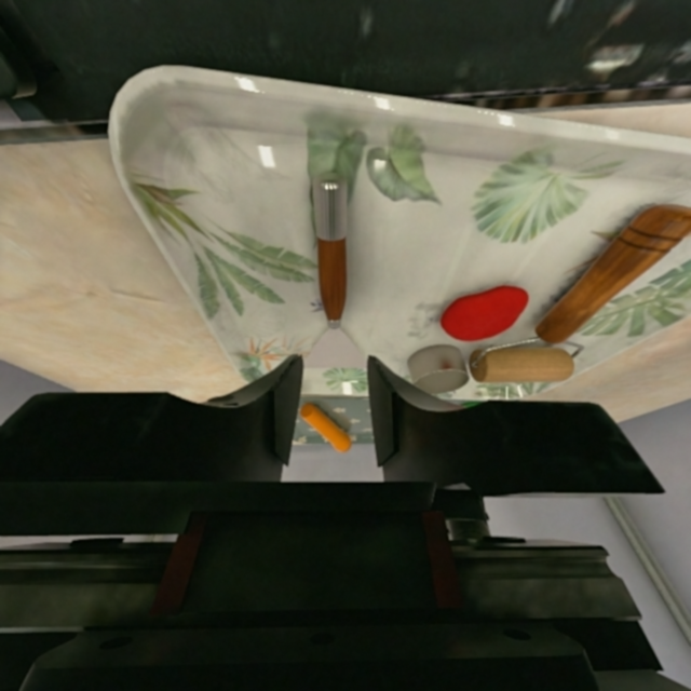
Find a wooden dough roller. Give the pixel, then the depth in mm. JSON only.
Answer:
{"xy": [624, 254], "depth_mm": 150}

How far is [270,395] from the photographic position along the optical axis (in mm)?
85

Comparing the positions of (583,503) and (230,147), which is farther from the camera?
(583,503)

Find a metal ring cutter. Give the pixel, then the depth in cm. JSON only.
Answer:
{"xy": [429, 370], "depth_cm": 25.2}

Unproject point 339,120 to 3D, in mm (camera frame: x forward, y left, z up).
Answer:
(104, 3, 107)

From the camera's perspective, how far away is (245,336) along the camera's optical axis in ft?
0.823

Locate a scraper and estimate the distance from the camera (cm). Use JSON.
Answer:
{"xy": [333, 203], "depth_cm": 12.6}

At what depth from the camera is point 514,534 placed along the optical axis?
0.559 metres

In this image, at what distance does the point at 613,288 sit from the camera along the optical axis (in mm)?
164

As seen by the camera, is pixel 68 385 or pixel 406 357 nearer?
pixel 406 357

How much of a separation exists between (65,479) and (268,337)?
0.769 ft

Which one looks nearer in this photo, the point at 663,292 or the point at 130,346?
the point at 663,292

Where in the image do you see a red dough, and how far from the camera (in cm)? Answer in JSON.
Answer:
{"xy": [486, 307], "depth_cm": 18.9}

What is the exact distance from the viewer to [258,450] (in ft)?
0.256

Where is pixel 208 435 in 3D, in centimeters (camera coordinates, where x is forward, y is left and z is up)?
(4.7, 2.9, -1.9)

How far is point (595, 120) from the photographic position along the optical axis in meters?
0.116

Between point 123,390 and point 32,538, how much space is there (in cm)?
28.9

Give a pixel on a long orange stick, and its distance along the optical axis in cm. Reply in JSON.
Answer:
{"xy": [317, 419], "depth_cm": 40.9}

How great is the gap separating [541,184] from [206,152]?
0.199 m

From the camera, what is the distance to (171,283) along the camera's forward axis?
0.649ft

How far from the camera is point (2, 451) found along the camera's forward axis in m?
0.028

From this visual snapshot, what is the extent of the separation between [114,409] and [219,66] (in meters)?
0.156
